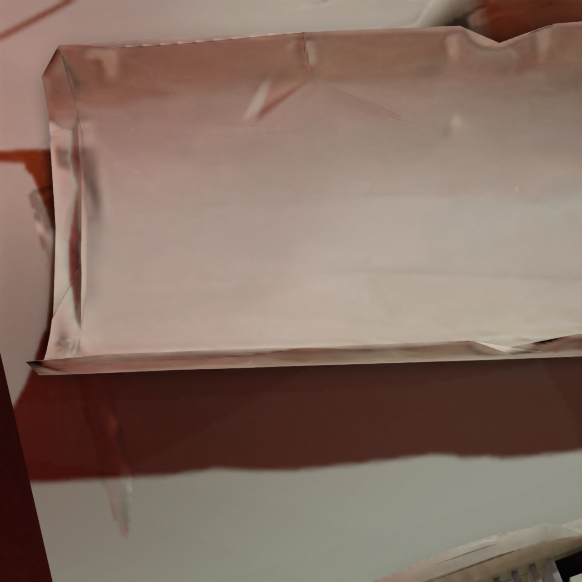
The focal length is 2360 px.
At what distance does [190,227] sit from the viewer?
64.0 cm

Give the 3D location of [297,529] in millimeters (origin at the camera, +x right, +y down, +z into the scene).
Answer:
(2, 62, 610)

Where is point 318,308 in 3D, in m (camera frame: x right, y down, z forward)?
(0.007, 0.005, 0.625)

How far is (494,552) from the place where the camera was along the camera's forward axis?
0.512m

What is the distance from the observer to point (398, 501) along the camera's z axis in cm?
61.1

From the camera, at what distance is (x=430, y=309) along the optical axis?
0.622m

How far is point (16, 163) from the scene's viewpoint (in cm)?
65.5

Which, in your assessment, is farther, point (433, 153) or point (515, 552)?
point (433, 153)

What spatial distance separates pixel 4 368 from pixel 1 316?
1.5cm

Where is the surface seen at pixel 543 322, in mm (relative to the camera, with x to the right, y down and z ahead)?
(66, 8, 614)

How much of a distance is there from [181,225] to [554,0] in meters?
0.124

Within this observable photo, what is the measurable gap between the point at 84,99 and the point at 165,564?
0.127 metres

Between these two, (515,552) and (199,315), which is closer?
(515,552)

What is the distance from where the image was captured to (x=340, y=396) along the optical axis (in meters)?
0.623

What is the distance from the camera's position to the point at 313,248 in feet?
2.084

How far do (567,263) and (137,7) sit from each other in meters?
0.145

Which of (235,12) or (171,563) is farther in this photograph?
(235,12)

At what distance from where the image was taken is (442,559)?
1.675ft

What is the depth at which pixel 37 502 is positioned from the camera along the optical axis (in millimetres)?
618

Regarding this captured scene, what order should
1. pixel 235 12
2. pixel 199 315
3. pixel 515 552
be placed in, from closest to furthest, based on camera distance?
pixel 515 552, pixel 199 315, pixel 235 12

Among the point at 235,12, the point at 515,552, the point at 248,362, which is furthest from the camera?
the point at 235,12

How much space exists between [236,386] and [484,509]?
7.4 centimetres

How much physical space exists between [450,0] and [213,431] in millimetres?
142
